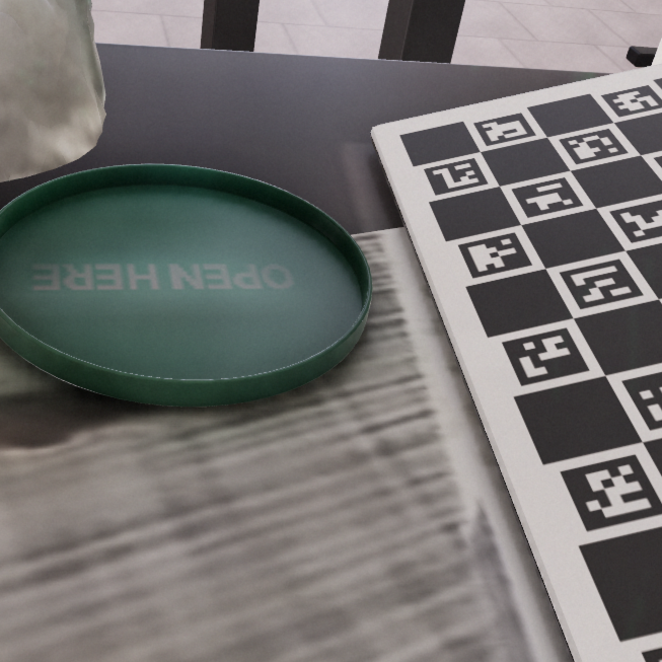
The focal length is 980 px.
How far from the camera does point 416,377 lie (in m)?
0.216

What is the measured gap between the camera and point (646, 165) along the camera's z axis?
26.3 cm

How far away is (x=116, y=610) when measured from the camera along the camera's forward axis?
0.513 feet

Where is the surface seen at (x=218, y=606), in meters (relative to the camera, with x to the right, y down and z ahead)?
(-0.018, 0.045, 0.160)

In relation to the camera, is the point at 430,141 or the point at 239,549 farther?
the point at 430,141

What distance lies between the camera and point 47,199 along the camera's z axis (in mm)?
243

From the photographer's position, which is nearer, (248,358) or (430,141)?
(248,358)

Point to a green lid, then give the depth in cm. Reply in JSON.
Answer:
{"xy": [171, 329], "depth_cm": 21.2}

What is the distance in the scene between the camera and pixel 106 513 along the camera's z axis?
0.172 meters

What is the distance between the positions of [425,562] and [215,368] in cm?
6.1

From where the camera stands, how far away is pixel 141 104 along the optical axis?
1.010 ft

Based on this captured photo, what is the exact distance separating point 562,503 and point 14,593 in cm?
9.7

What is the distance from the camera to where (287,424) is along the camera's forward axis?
197 millimetres

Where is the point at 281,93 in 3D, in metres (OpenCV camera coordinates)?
(-0.017, -0.080, 0.332)

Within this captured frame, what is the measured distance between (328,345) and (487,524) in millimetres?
55

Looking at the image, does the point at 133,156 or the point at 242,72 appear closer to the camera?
the point at 133,156

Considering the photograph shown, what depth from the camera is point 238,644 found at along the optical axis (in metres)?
0.155

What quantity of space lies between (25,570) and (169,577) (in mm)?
23
